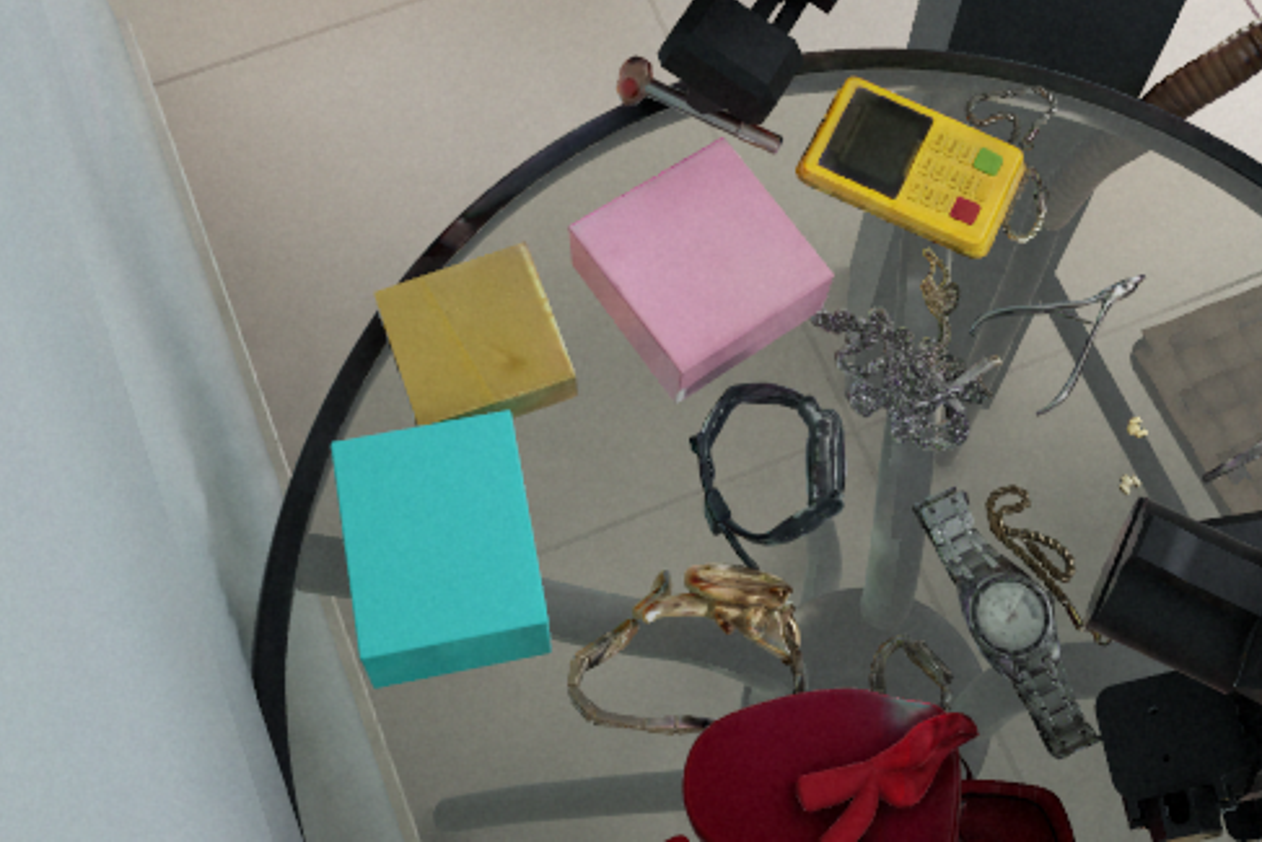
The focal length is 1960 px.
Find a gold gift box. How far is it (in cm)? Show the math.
Position in the image: (506, 340)
Endpoints: (399, 370), (554, 318)
Span in the image = √((554 - 399)² + (370 - 318)²) = 163 px
Actual span ≈ 8.2 cm
Distance = focal length × actual span / span in the image = 1960 × 8.2 / 163 = 98.6 cm
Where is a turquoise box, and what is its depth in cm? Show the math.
Position in the image: (418, 529)
Endpoints: (415, 427), (460, 670)
Span in the image = √((460 - 415)² + (670 - 427)²) = 247 px
Actual span ≈ 11.9 cm
Distance = focal length × actual span / span in the image = 1960 × 11.9 / 247 = 94.4 cm
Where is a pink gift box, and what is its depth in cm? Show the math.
Position in the image: (706, 307)
Endpoints: (644, 181), (757, 352)
Span in the image = √((757 - 644)² + (352 - 181)²) = 205 px
Actual span ≈ 10.8 cm
Distance = focal length × actual span / span in the image = 1960 × 10.8 / 205 = 103.3 cm
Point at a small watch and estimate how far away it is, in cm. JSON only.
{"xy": [934, 669], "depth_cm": 95.4}
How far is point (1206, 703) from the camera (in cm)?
81.3
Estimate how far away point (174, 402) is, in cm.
109.1
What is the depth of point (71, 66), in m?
1.237
